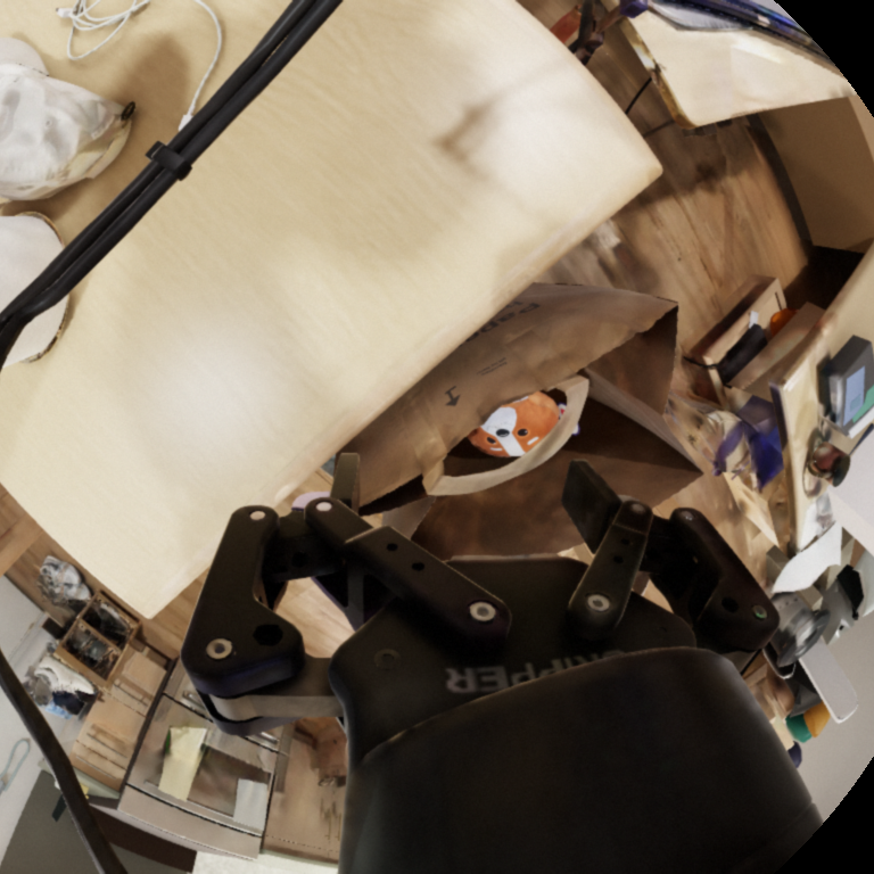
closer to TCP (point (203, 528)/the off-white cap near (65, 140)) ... Point (203, 528)
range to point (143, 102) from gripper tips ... 36.5 centimeters
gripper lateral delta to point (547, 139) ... Right 8.5 centimeters
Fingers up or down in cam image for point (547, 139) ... Up
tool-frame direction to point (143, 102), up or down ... Up
